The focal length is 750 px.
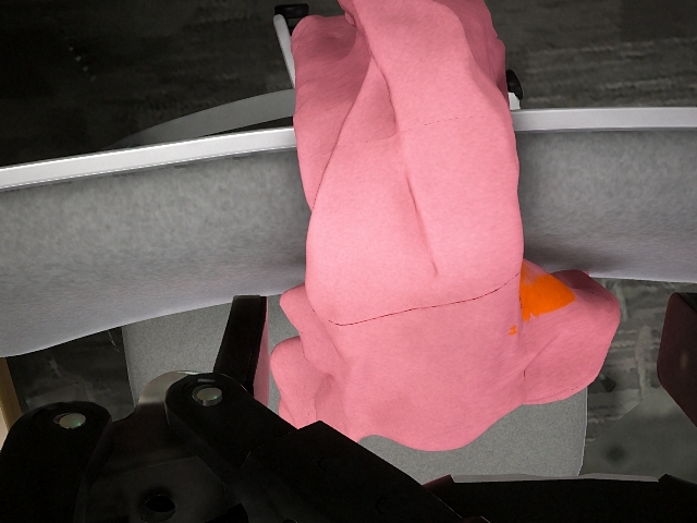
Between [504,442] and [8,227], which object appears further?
[504,442]

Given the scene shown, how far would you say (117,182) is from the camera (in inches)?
9.47

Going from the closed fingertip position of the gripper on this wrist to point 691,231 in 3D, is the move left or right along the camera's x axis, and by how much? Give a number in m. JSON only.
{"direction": "right", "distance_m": 0.096}

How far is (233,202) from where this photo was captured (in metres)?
0.242

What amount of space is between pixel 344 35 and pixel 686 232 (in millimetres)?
163

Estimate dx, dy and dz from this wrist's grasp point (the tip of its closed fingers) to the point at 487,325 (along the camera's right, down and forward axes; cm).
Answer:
(1.8, 1.0, 5.9)

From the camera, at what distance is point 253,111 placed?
0.780 meters

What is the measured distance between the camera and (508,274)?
229 mm

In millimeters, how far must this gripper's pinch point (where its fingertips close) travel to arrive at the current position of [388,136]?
68

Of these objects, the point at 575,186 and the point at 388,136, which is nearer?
the point at 388,136

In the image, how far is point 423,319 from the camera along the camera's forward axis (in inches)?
9.07

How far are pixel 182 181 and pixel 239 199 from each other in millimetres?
19

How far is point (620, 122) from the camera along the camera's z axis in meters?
0.239

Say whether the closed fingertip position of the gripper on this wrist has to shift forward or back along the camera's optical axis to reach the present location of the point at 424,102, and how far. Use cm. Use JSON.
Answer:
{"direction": "forward", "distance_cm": 4.4}

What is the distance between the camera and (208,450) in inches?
3.91

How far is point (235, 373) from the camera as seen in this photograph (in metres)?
0.126

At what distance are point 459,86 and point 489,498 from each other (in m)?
0.147

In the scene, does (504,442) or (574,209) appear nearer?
(574,209)

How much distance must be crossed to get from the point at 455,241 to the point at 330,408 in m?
0.100

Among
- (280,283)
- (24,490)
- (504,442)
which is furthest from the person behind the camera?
(504,442)

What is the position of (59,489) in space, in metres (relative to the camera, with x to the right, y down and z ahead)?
(-0.036, 0.028, 0.093)

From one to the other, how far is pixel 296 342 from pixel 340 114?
0.391 feet

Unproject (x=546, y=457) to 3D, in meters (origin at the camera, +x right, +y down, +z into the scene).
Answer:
(0.226, 0.223, 0.859)

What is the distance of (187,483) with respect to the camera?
0.112 meters

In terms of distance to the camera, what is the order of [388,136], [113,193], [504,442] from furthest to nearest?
[504,442]
[113,193]
[388,136]

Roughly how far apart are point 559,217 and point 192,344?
610 millimetres

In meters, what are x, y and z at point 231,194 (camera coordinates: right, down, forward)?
(-0.038, -0.021, 0.241)
